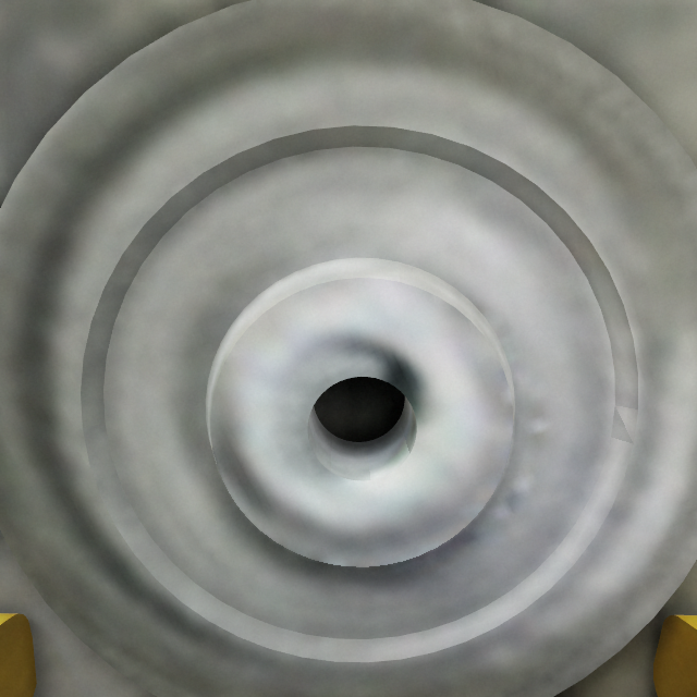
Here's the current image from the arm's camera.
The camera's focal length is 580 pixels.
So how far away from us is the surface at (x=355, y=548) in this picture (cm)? Depth: 7.0 cm.
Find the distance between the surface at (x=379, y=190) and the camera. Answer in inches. Depth: 2.7 in.
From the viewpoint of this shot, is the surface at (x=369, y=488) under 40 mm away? No.
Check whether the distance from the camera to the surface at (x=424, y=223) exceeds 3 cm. Yes.
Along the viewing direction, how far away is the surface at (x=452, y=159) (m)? The camera is 0.067 m from the surface at (x=452, y=159).
